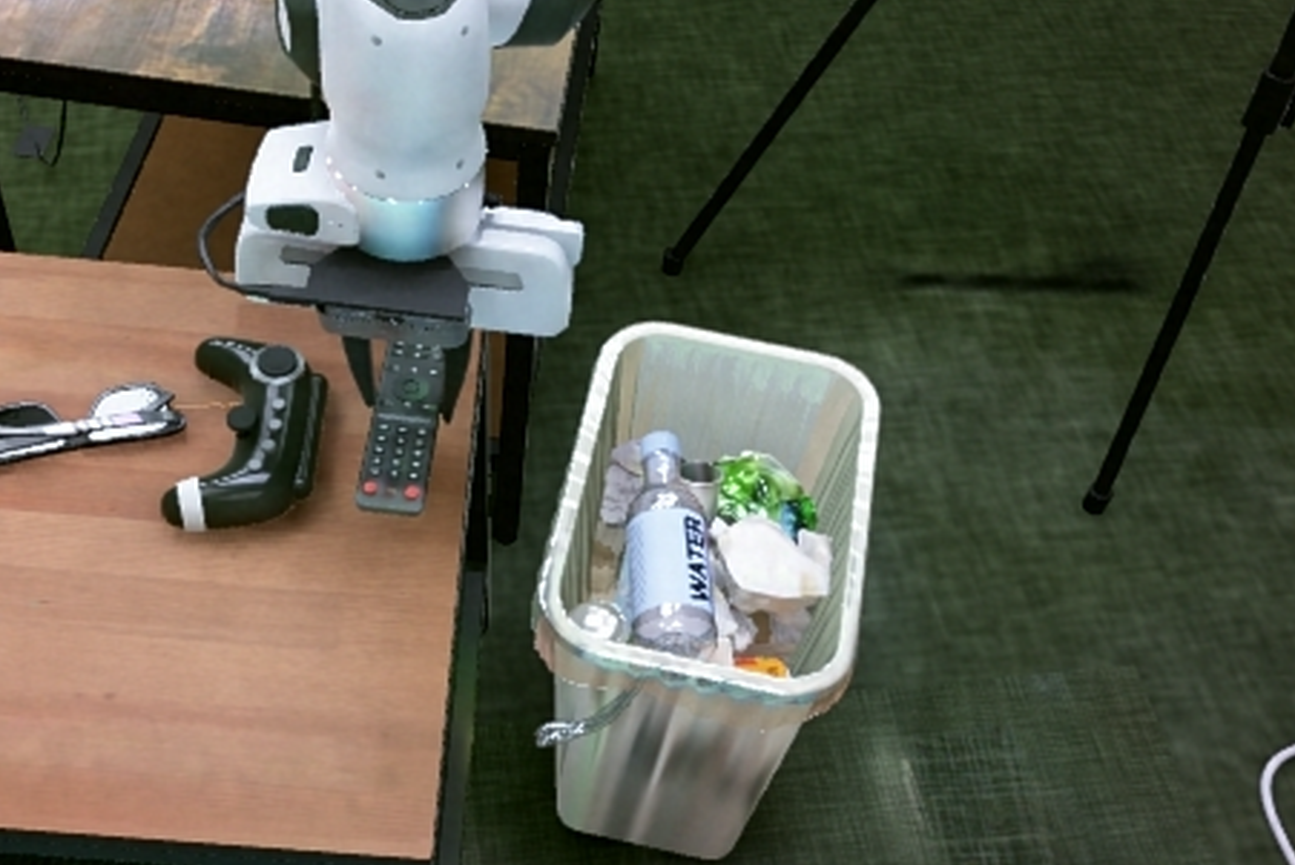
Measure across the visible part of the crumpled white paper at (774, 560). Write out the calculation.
True size ≈ 7.0 cm
Edges: (772, 523), (777, 612)
Apparent size = √((777 - 772)² + (612 - 523)²) = 89 px
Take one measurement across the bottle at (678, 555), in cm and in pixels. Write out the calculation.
True size ≈ 6.2 cm
Edges: (629, 559), (709, 554)
Apparent size = √((709 - 629)² + (559 - 554)²) = 80 px
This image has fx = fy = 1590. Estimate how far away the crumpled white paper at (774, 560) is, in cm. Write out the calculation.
Distance = focal length · true size / apparent size = 1590 · 7.0 / 89 = 125.1 cm
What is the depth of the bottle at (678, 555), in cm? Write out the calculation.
Distance = focal length · true size / apparent size = 1590 · 6.2 / 80 = 123.2 cm
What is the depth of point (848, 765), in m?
1.493
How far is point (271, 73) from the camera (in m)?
1.217
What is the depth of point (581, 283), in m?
1.876
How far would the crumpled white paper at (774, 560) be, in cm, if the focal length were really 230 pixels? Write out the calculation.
Distance = focal length · true size / apparent size = 230 · 7.0 / 89 = 18.1 cm
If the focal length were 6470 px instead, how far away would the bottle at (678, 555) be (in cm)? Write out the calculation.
Distance = focal length · true size / apparent size = 6470 · 6.2 / 80 = 501.4 cm
